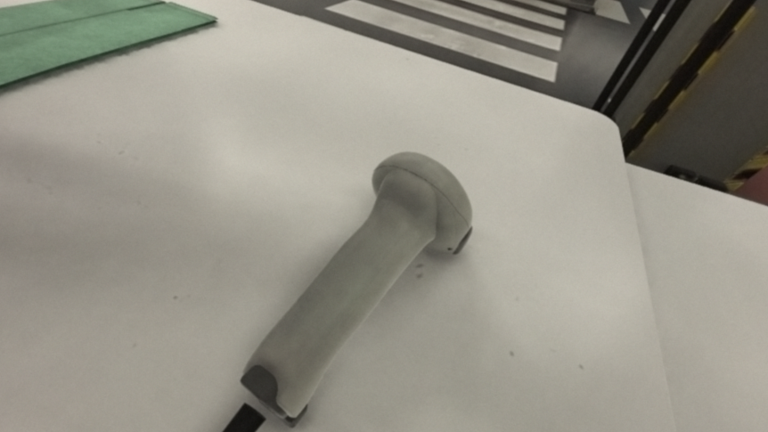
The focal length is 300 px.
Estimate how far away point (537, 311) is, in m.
0.206
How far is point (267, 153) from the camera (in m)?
0.267
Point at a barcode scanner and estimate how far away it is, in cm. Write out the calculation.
Position in the image: (346, 293)
Opposite edges: (247, 390), (451, 173)
Span in the image = √((451 − 247)² + (390 − 173)²) = 298 px
Actual span ≈ 12.5 cm
Depth = focal length × actual span ÷ span in the image = 300 × 12.5 ÷ 298 = 12.6 cm
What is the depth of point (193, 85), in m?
0.318
